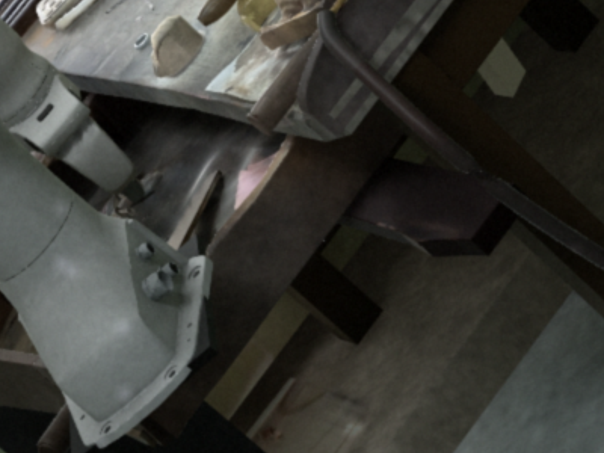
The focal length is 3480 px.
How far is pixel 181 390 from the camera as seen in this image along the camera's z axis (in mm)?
3330

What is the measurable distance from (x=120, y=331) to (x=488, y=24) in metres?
0.49

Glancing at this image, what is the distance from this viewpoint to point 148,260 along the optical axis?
312.6cm

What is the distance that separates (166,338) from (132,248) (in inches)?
3.85

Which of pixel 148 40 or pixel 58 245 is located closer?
pixel 58 245

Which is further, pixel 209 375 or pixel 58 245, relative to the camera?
pixel 209 375

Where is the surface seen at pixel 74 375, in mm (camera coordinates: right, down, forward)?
(-200, 131, 3070)

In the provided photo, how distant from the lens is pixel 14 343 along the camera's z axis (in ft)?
12.16

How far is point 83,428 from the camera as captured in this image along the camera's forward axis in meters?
3.11

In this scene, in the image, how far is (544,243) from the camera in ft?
10.90

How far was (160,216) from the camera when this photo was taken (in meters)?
3.62

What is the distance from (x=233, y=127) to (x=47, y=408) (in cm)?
35.0

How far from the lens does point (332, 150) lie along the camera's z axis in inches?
132.75

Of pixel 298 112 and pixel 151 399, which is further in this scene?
pixel 298 112

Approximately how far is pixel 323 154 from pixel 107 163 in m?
0.26

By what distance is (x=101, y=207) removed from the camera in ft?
12.28

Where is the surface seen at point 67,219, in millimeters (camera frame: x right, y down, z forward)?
(-209, -6, 3095)

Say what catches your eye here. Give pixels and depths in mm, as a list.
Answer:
- beige rounded block [172,43]: 3522 mm
